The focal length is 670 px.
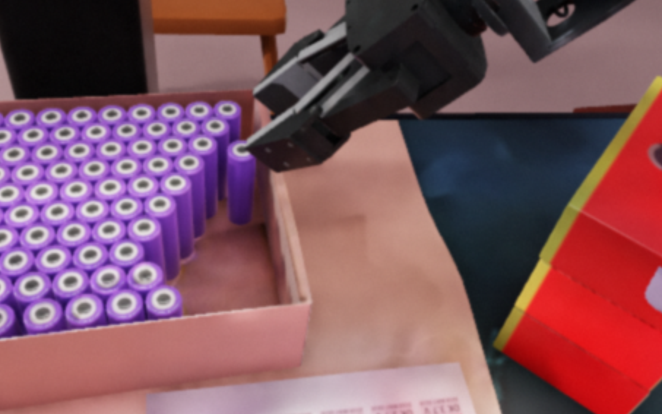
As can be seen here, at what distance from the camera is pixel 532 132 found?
57.6cm

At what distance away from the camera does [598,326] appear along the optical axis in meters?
0.37

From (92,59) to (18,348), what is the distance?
0.47 meters

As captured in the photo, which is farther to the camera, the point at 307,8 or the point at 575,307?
the point at 307,8

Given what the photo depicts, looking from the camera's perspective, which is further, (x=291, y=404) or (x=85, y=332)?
(x=291, y=404)

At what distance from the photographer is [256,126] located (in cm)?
47.3

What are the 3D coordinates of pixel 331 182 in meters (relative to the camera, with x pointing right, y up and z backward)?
(0.000, 0.019, -0.508)

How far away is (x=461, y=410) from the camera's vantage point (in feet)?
1.30

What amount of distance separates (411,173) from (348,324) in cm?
14.7

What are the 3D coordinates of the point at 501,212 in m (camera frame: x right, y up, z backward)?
(0.129, -0.004, -0.509)

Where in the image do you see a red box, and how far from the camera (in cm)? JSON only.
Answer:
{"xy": [633, 186], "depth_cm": 34.8}

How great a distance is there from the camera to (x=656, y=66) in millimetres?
2005

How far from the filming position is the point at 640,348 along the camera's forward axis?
14.10 inches

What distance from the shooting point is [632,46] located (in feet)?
6.78

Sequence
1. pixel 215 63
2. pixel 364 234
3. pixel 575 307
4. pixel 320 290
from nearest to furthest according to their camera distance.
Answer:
pixel 575 307, pixel 320 290, pixel 364 234, pixel 215 63

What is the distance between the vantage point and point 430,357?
0.42 metres

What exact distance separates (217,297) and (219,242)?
0.145 feet

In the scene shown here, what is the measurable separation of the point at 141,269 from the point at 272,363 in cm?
9.5
